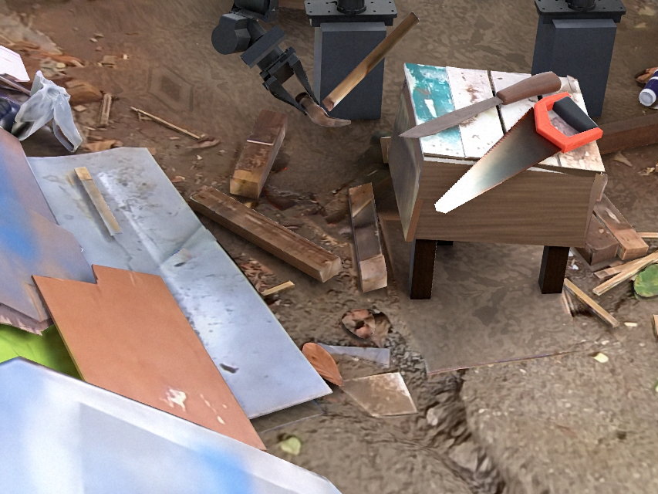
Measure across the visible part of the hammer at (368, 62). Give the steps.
Physical size ≈ 25.1 cm
Edges: (325, 106), (416, 15)
Apparent size = √((416 − 325)² + (106 − 15)²) = 129 px
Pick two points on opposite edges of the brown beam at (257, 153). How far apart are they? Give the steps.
Physical size ≈ 7.2 cm
Edges: (243, 147), (273, 160)
Apparent size = √((273 − 243)² + (160 − 147)²) = 33 px
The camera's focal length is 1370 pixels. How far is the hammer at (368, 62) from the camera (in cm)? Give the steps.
Depth = focal length × physical size ÷ apparent size = 1370 × 25.1 ÷ 129 = 266.6 cm
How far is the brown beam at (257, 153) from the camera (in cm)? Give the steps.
Depth = focal length × physical size ÷ apparent size = 1370 × 7.2 ÷ 33 = 298.9 cm
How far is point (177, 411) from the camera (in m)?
2.185
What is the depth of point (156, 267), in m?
2.583
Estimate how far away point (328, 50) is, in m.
2.988
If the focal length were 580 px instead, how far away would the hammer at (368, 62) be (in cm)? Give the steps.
Depth = focal length × physical size ÷ apparent size = 580 × 25.1 ÷ 129 = 112.9 cm
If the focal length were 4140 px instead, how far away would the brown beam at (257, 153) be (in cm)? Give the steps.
Depth = focal length × physical size ÷ apparent size = 4140 × 7.2 ÷ 33 = 903.3 cm
